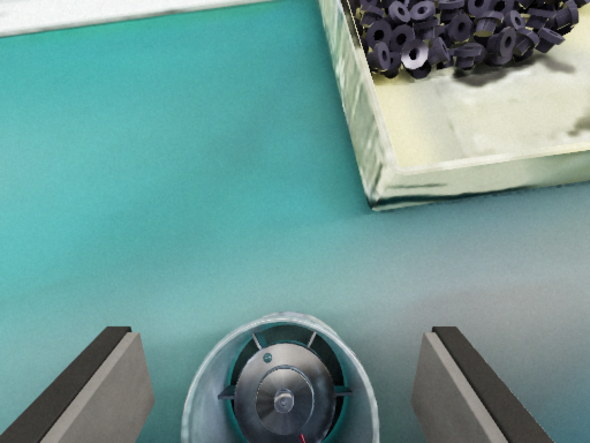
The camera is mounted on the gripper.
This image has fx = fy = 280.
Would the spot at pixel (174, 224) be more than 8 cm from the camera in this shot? yes
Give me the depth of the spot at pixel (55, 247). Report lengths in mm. I'd estimate 147 mm.
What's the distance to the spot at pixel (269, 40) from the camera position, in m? The spot at pixel (269, 40) sits about 0.199 m away.
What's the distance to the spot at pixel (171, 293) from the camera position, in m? It's 0.138 m away.
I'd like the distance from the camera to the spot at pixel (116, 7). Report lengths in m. The camera is 0.208 m from the spot at pixel (116, 7).
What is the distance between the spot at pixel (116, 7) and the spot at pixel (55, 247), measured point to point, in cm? approx 18.2 cm
